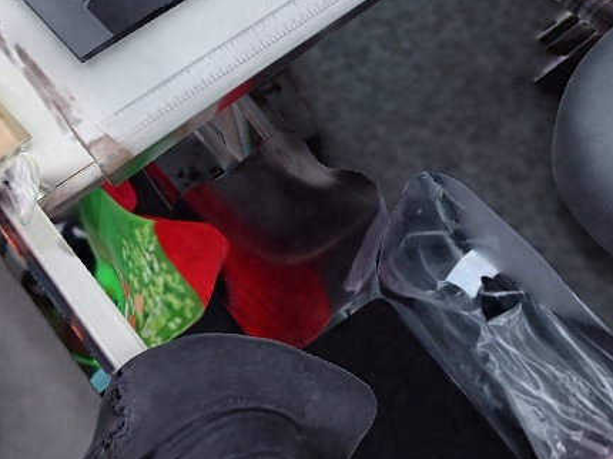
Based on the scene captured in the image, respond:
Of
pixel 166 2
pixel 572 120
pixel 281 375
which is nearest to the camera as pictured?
pixel 281 375

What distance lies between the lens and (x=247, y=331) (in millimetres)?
1128

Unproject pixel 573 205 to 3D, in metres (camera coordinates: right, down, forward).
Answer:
(0.443, -0.039, 1.400)

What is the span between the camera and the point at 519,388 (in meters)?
0.89

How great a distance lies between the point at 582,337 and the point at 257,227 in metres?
0.47

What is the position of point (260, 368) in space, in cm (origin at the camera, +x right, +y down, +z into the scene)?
(-3.5, 10.7, 67.2)

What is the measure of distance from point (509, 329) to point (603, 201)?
0.47 m

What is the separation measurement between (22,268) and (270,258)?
11.82 inches

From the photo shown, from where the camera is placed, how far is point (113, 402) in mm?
639

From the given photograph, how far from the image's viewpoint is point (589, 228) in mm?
1390

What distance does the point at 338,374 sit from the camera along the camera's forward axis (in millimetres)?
743

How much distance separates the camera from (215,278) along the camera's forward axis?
112.6cm

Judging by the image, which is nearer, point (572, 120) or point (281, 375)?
point (281, 375)

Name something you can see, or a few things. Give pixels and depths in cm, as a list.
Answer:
- clear plastic bag [464,280]: 92.8 cm

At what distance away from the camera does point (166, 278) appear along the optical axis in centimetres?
112.1

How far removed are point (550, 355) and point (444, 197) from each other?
0.21m

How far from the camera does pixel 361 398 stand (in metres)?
0.76
